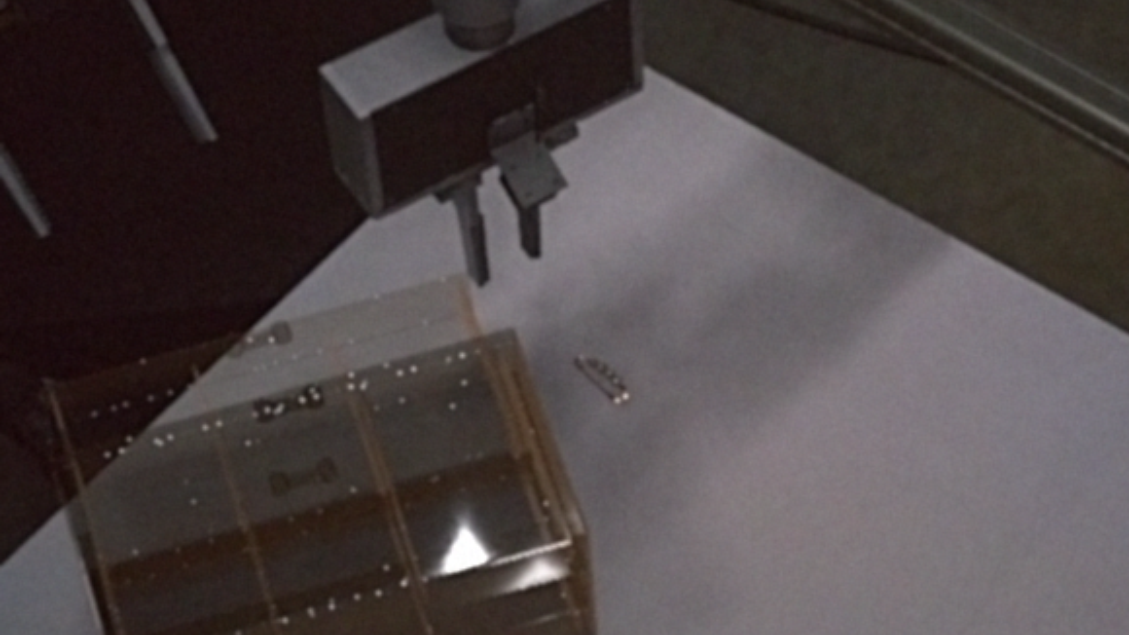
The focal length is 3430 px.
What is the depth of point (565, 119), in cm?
175.4
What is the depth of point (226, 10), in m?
2.371
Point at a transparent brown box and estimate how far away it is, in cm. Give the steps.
Location: (279, 542)
Endpoints: (85, 587), (558, 451)
Span in the image = √((558 − 85)² + (587 − 451)²) = 492 px
Real span ≈ 23.4 cm
Depth = focal length × real span ÷ span in the image = 3430 × 23.4 ÷ 492 = 163.1 cm
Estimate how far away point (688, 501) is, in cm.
177.8
